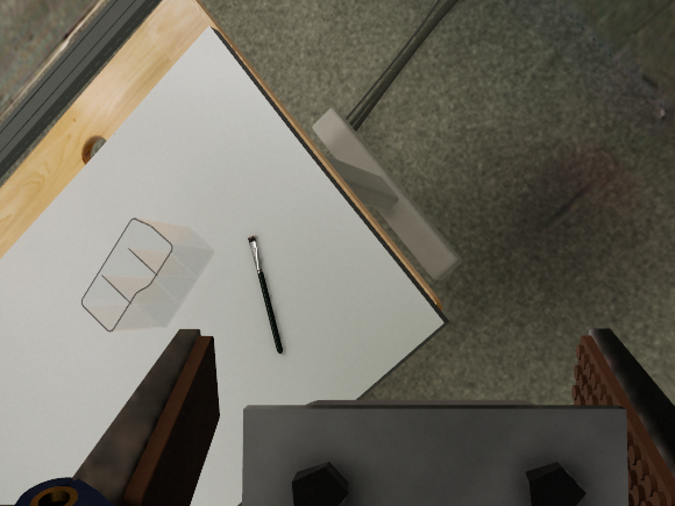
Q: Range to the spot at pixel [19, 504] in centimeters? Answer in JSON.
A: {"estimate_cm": 10.6}
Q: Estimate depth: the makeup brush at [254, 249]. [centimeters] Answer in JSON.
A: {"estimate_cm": 96.0}
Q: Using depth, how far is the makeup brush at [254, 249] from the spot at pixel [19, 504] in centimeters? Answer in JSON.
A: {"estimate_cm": 85.7}
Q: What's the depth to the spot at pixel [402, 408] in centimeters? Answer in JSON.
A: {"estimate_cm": 5.5}
